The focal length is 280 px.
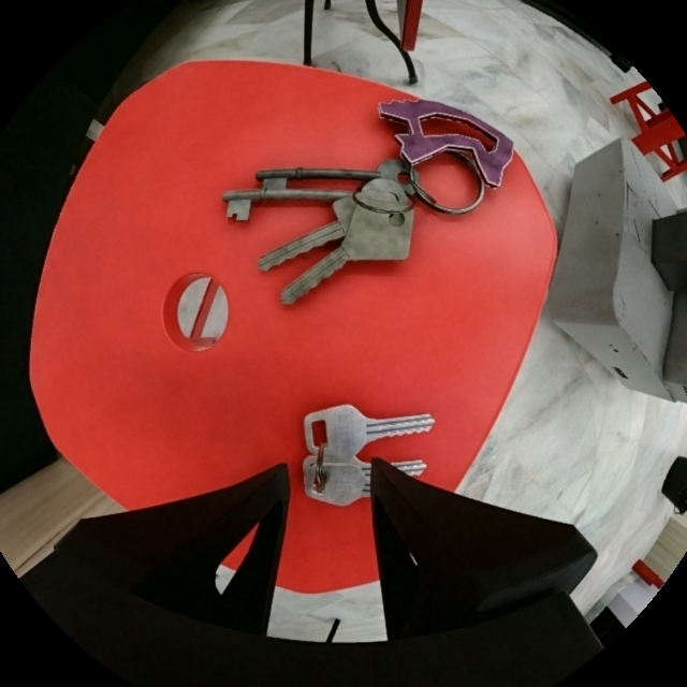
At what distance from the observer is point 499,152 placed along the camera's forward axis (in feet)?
0.280

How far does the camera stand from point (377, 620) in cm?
64.2

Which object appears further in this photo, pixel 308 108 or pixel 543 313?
pixel 543 313

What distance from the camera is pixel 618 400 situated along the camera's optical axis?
1.868ft

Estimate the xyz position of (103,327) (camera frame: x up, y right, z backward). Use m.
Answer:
(0.008, -0.119, -0.101)

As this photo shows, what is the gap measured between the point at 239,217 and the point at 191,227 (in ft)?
0.082

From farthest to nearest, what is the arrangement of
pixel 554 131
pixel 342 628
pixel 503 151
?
pixel 342 628
pixel 554 131
pixel 503 151

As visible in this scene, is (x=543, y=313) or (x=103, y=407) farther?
(x=543, y=313)

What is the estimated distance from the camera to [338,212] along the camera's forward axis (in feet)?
0.303

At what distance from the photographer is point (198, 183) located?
0.313 ft

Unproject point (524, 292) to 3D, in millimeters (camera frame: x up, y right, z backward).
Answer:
(22, 78, -101)

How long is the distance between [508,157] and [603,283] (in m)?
0.438

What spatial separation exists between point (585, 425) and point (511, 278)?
33.38 inches

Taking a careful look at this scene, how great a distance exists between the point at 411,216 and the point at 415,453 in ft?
0.304

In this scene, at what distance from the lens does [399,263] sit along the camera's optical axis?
0.327 feet

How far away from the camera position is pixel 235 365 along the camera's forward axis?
0.103m

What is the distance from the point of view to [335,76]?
9.0cm
